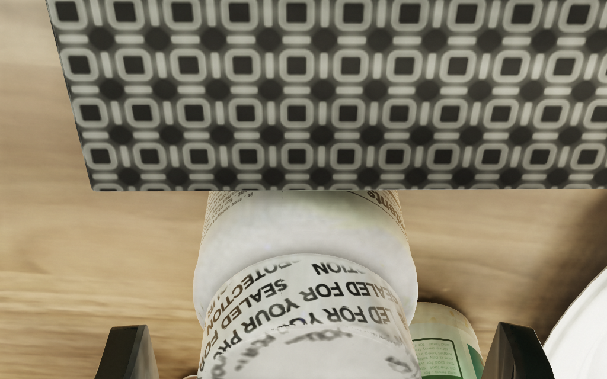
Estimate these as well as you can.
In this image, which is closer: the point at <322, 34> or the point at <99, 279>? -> The point at <322, 34>.
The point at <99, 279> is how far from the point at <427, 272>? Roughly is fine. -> ~11cm
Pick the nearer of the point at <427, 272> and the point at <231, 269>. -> The point at <231, 269> is nearer the lens.
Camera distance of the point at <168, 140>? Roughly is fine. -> It's about 11cm away.
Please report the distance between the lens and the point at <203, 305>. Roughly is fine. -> Depth: 13cm.
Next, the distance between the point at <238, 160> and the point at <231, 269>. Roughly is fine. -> Around 2cm, point to point.
